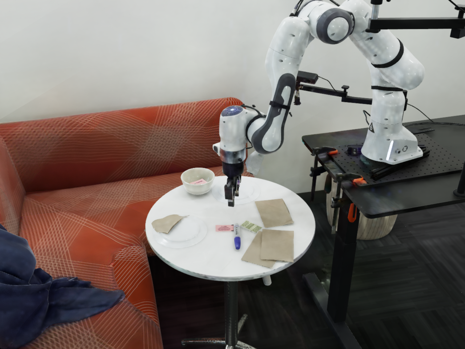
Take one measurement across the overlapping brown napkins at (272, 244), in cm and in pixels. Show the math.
Real size ≈ 10.7 cm
Edge pixels: (261, 244), (293, 246)
Apparent size = √((293 - 261)² + (246 - 244)²) = 32 px
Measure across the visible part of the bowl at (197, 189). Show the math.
Real size ≈ 12.0 cm
Edge pixels: (182, 181), (213, 181)
Apparent size = 213 - 182 = 31 px
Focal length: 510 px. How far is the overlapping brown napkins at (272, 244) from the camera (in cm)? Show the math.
Depth = focal length · real size / apparent size = 510 · 10.7 / 32 = 170.5 cm
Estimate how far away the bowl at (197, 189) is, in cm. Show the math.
Depth = focal length · real size / apparent size = 510 · 12.0 / 31 = 197.4 cm
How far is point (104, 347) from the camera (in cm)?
167.0
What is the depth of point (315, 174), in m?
1.994
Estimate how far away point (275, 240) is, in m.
1.718
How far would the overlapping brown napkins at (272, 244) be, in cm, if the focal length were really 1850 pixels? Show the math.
Depth = focal length · real size / apparent size = 1850 · 10.7 / 32 = 618.6 cm
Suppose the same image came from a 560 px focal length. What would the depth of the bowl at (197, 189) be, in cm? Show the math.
Depth = focal length · real size / apparent size = 560 · 12.0 / 31 = 216.8 cm
